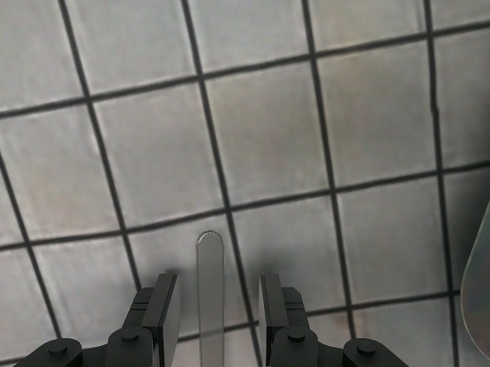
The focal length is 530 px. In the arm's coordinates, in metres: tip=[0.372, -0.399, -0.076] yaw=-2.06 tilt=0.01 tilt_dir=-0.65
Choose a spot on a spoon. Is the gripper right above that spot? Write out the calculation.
Spoon: pixel (209, 245)
Where the gripper would land: (219, 294)
Offset right in the picture ≈ -0.003 m
Offset up in the picture ≈ 0.020 m
Picture right, in the arm's axes = (cos(yaw), sin(yaw)) = (cos(-2.06), sin(-2.06)) = (-0.470, -0.883)
Picture up, in the arm's axes = (-sin(yaw), cos(yaw)) = (0.883, -0.470)
Move = offset right * picture right + offset up * picture up = -0.003 * (-0.470, -0.883) + 0.020 * (0.883, -0.470) = (0.019, -0.007) m
Goal = tip + move = (0.372, -0.399) + (0.019, -0.007) = (0.391, -0.406) m
Distance to move = sqrt(0.019^2 + (-0.007)^2) = 0.02025 m
Lined up (within 0.02 m)? 0.02025 >= 0.02, so no
